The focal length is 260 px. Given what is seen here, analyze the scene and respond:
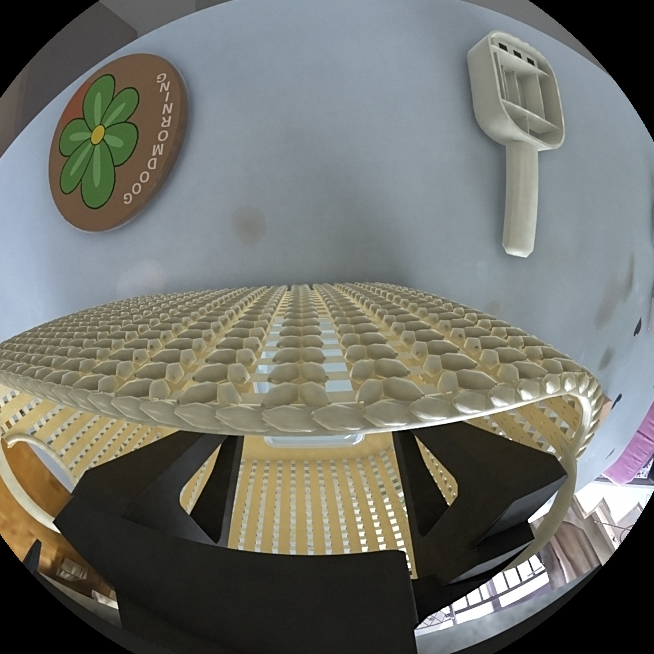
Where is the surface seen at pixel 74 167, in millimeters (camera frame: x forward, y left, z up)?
(70, 127, 80)

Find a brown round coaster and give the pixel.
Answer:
[92,163]

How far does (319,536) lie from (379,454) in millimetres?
65

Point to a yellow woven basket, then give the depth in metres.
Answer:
[214, 369], 0.032 metres

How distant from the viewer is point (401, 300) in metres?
0.065

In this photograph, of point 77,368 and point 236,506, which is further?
point 236,506

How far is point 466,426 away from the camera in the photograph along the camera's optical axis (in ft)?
0.210

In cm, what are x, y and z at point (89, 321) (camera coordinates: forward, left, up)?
(5.8, 7.4, 0.1)

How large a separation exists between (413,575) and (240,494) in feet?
0.365

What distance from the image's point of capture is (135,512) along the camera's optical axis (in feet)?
0.109

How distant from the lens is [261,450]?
0.502ft

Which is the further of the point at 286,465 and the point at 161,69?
the point at 286,465

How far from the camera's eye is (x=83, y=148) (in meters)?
0.067

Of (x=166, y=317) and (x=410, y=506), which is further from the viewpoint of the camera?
(x=410, y=506)

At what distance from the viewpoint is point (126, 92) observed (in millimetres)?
59

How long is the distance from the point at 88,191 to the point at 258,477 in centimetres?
19.0

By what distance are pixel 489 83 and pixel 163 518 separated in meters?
0.179

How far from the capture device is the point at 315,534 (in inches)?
4.55

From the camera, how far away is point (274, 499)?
13.4cm
